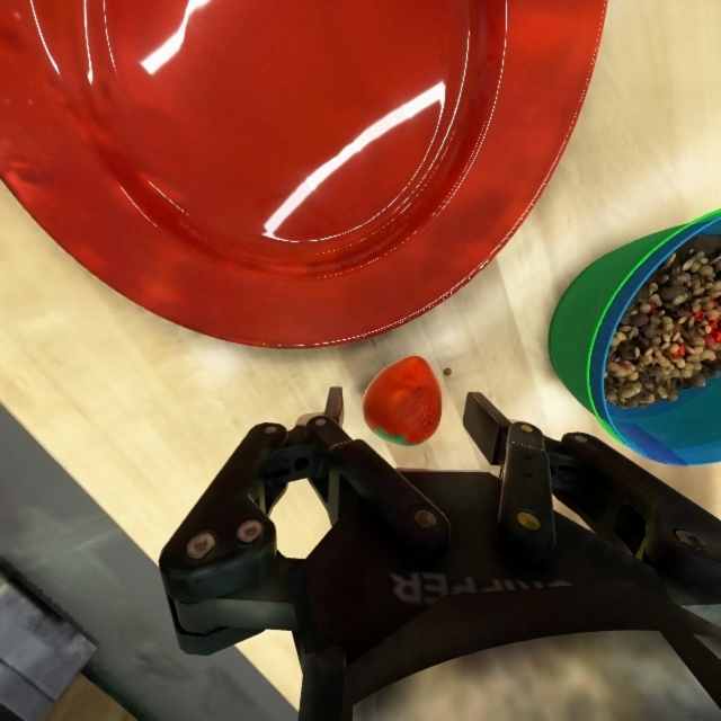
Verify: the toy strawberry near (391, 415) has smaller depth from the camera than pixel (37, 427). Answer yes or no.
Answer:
Yes.
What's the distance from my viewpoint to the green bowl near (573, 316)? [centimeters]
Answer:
14.7
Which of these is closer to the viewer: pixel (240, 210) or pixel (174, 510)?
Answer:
pixel (240, 210)
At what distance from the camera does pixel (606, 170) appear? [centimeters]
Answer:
15.2
